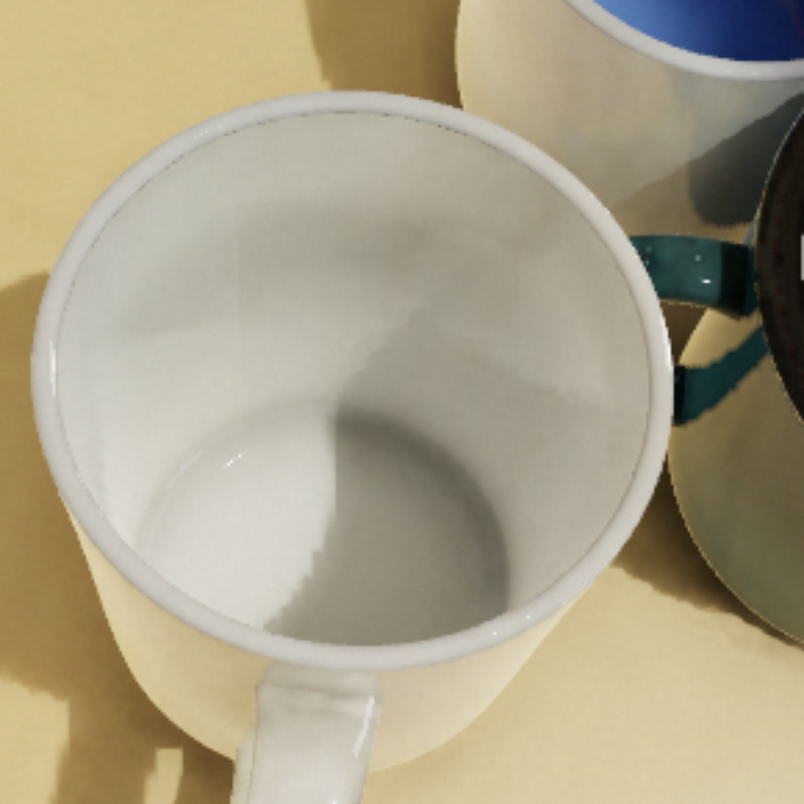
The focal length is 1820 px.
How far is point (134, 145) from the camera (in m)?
0.405
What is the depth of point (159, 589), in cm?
25.0
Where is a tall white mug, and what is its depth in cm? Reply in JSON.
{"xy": [317, 400], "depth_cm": 38.1}
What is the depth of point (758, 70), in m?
0.323
